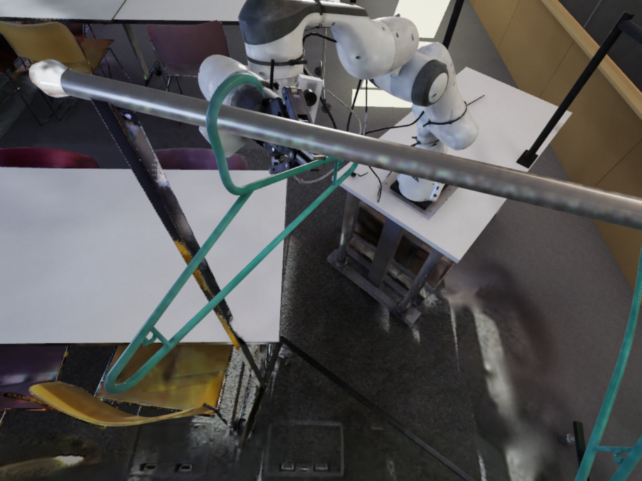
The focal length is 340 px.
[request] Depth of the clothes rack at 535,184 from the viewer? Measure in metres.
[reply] ~0.28 meters
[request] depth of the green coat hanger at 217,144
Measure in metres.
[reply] ~0.26 meters
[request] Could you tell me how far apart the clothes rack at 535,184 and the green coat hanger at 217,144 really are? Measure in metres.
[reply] ~0.25 meters
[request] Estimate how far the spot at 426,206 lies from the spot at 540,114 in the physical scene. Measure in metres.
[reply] ~0.96 meters
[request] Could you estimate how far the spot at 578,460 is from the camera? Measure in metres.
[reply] ~1.43 meters
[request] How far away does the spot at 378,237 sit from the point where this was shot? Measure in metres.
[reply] ~1.94 meters
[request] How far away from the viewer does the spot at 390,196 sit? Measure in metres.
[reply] ~1.41 meters
